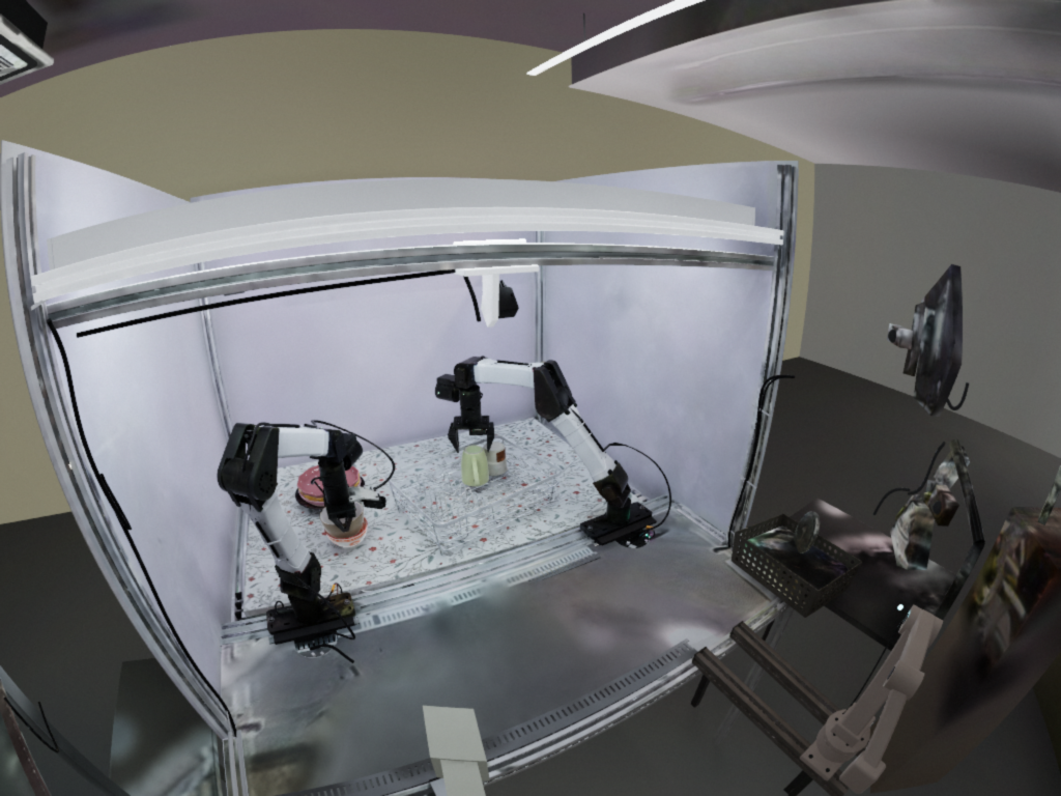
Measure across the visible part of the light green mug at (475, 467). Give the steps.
Real size: about 12.3 cm
Edges: (475, 445), (475, 486)
Size in the image = 486 - 445 = 41 px
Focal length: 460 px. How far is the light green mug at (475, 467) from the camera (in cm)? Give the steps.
Distance from the camera = focal length * real size / size in the image = 460 * 12.3 / 41 = 138.0 cm
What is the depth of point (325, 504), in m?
0.965
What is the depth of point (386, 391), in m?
1.607
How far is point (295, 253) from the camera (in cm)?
130.1
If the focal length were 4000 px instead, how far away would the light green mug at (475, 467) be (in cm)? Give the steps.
Distance from the camera = focal length * real size / size in the image = 4000 * 12.3 / 41 = 1200.0 cm
